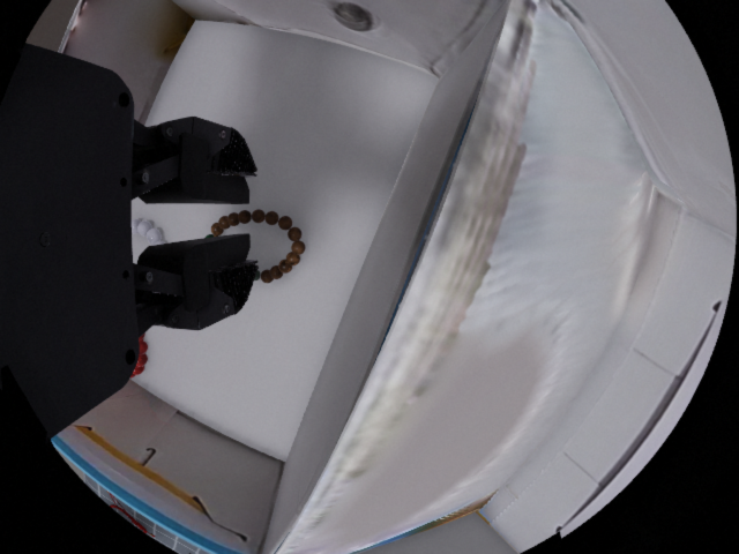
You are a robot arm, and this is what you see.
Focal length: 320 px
What's the range from the camera to point (289, 335) (m)? Answer in JSON.
Answer:
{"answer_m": 0.22}
Depth reading at point (283, 180) (m)? Answer in JSON.
Answer:
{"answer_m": 0.20}
between point (333, 447) and point (312, 285) which is further from camera
Answer in JSON.
Answer:
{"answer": "point (312, 285)"}
What's the as-the-crow-flies distance from point (625, 481) to point (283, 180) (m)? Answer in JSON.
Answer:
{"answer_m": 0.36}
how far point (312, 285) from point (289, 335)
In m, please. Answer in JSON.
Answer:
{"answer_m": 0.04}
Report the depth value at point (595, 455). In m, please. Answer in JSON.
Answer:
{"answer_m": 0.20}
How much distance separates the camera from point (625, 481) (m)? Answer in JSON.
Answer:
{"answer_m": 0.17}
